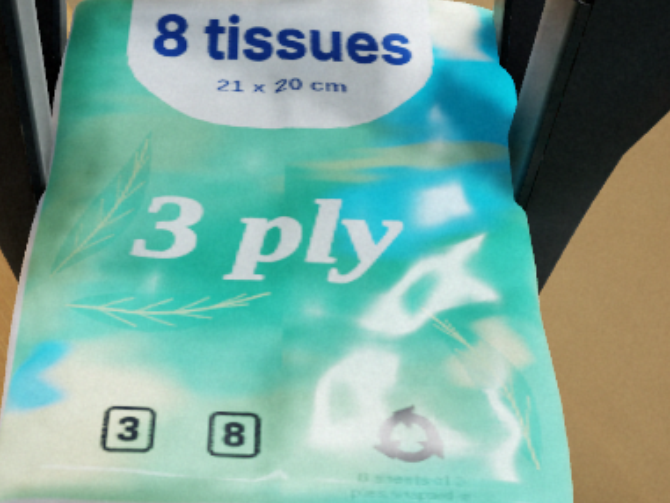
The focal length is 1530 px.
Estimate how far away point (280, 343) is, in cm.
13.8
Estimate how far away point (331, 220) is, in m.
0.15
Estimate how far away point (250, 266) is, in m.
0.14
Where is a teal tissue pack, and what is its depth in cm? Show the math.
Location: (342, 438)
Endpoints: (14, 310), (541, 321)
Size in the image = √((541 - 14)² + (321 - 310)²) = 527 px
Real size ≈ 4.9 cm
Depth = focal length × real size / size in the image = 1530 × 4.9 / 527 = 14.2 cm
